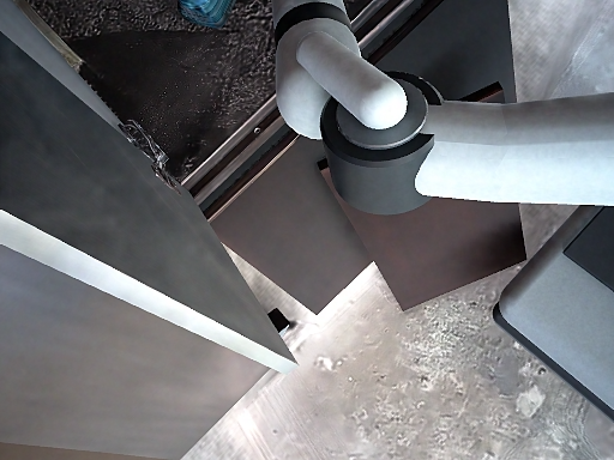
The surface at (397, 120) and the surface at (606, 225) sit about 84 cm from each other.
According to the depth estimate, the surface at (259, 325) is 78 cm from the camera.
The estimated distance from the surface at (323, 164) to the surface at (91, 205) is 55 cm.
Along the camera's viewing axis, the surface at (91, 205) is 52 cm out.
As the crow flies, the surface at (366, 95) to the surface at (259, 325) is 35 cm.
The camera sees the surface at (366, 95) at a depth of 50 cm.
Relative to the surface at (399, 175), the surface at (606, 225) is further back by 72 cm.
